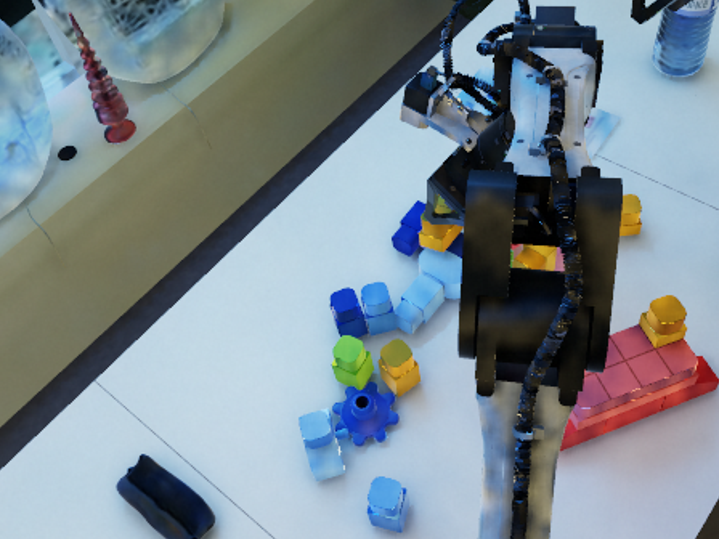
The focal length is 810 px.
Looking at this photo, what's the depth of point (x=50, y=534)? 817 mm
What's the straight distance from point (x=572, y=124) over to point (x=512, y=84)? 103 mm
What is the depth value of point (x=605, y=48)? 1113 mm
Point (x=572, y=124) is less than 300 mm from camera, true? nope
